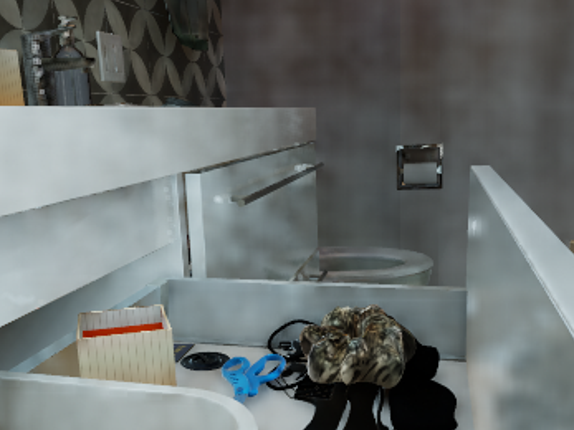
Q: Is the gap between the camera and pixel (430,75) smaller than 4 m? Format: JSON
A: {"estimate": true}
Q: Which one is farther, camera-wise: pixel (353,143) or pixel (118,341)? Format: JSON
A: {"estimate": "pixel (353,143)"}
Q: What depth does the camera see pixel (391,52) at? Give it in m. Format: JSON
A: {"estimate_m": 2.24}
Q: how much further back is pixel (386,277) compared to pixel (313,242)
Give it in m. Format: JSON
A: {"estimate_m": 0.35}
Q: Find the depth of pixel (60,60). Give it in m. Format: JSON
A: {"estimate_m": 1.12}
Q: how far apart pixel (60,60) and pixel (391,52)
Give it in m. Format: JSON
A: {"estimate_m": 1.38}
